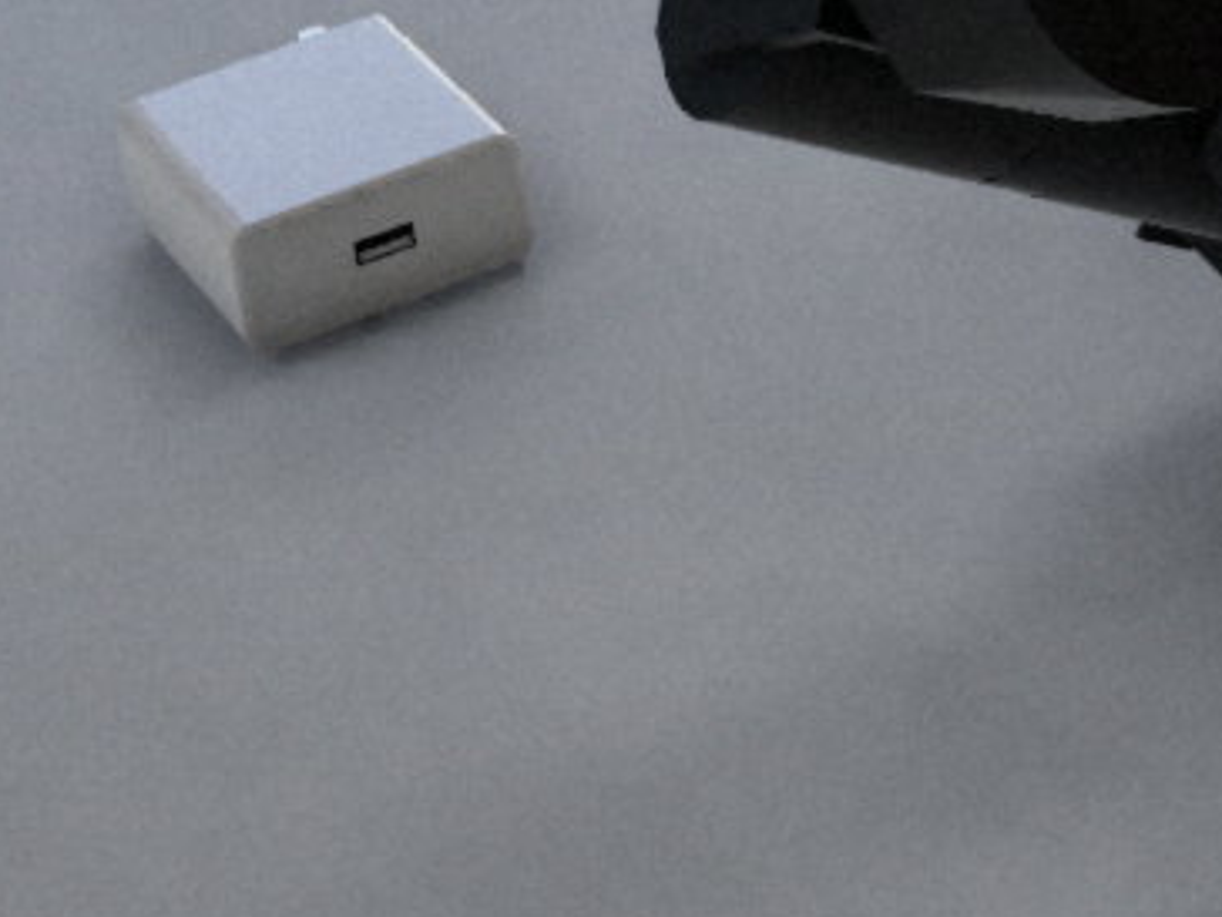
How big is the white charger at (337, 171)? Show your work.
Physical span ≈ 6.9 cm
Edge pixels: (158, 239), (489, 115)
Apparent span = sqrt((489 - 158)^2 + (239 - 115)^2) = 353 px
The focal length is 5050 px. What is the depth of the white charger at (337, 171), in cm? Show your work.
Depth = focal length * physical span / apparent span = 5050 * 6.9 / 353 = 98.7 cm
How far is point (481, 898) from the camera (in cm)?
79.3
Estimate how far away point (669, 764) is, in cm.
81.4
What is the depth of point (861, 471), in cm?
87.4
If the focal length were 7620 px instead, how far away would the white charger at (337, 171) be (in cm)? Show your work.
Depth = focal length * physical span / apparent span = 7620 * 6.9 / 353 = 148.9 cm
